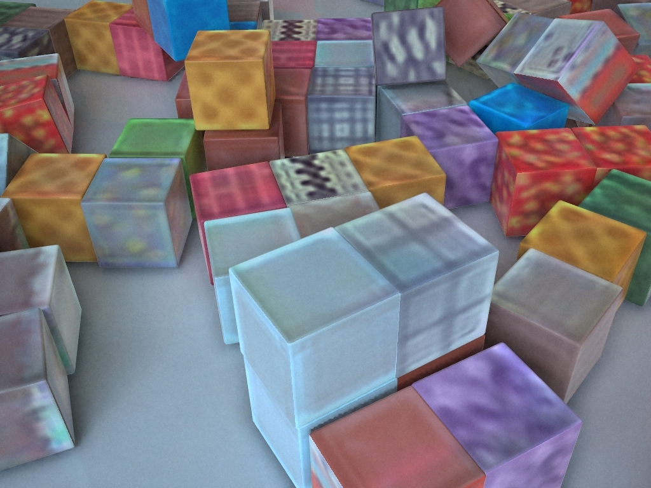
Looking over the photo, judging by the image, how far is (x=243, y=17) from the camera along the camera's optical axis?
9.81 inches

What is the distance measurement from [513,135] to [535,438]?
0.095 m

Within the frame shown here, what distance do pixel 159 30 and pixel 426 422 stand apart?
16.5 cm

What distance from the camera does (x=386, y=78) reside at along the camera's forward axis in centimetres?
19.7

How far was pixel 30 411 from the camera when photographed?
0.122 metres

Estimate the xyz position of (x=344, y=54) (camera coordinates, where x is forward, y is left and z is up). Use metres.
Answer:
(0.221, -0.006, 0.061)

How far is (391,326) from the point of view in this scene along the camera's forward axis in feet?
0.355

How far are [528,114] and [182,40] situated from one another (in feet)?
0.357

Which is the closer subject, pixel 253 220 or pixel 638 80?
pixel 253 220

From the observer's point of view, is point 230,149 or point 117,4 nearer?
point 230,149

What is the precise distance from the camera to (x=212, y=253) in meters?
0.145

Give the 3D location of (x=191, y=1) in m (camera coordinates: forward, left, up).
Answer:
(0.212, 0.041, 0.075)

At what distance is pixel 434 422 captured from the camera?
11.0 centimetres

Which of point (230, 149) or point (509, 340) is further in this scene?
point (230, 149)

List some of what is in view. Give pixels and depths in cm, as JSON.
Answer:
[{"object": "yellow block", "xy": [241, 102], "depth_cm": 18.0}, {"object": "spotted dark grey block", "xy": [397, 60], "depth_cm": 19.5}]

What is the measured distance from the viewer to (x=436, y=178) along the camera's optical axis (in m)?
0.166

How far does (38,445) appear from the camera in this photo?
0.128 meters

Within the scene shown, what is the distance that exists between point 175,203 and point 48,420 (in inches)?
2.45
